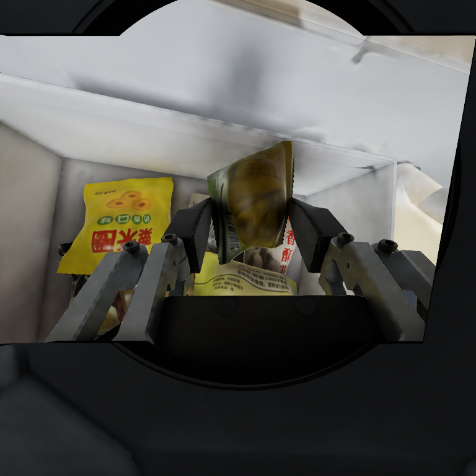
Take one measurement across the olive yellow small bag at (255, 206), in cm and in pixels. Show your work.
Actual size ≈ 5.3 cm
Opposite edges: (248, 155), (262, 247)
Size in pixels = √((262 - 248)² + (247 - 155)²) = 93 px
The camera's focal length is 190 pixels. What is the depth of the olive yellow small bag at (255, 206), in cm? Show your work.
Depth = focal length · actual size / size in pixels = 190 · 5.3 / 93 = 10.8 cm
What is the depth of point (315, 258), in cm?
8.3
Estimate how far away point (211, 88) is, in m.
0.20
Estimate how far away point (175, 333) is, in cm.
4.3
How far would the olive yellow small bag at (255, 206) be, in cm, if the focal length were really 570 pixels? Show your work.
Depth = focal length · actual size / size in pixels = 570 · 5.3 / 93 = 32.5 cm
